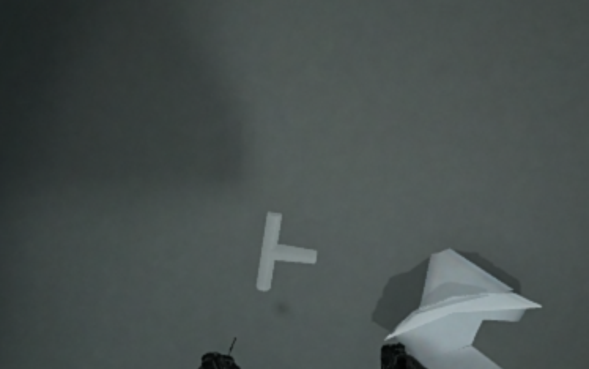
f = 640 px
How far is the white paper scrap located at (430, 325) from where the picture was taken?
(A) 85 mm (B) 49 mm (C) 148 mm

C

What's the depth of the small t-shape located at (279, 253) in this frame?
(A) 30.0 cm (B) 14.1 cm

B

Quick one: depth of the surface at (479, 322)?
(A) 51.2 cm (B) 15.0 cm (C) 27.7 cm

B

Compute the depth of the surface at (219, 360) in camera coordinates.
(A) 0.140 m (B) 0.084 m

B

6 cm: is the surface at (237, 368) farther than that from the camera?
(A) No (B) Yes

B

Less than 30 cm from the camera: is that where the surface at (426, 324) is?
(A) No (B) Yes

B

